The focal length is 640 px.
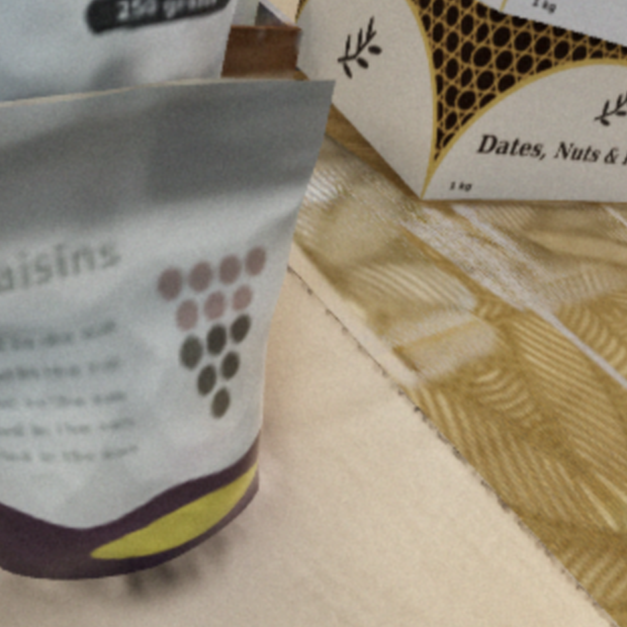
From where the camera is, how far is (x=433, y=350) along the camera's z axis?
0.758 ft

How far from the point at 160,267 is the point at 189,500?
0.058 meters

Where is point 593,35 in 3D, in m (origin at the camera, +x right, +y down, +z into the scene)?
(0.130, -0.137, 0.266)

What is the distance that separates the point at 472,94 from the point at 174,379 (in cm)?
21.8

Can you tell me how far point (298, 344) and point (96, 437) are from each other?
0.367 ft

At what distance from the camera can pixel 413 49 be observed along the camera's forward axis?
0.304 meters

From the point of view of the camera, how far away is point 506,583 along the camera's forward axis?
0.163 metres

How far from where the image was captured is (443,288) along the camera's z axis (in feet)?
0.862

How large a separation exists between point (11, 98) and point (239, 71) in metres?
0.302

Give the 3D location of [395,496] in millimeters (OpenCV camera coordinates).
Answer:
(24, 54, 181)

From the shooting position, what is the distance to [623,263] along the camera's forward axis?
0.318m

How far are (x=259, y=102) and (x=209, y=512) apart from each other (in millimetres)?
96

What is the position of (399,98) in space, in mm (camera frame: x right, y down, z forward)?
(43, -114, 321)

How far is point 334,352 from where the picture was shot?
0.224m

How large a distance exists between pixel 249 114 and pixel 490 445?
0.137 meters

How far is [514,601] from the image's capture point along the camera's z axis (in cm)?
15.9

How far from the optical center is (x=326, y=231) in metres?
0.278

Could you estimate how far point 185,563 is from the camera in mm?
153
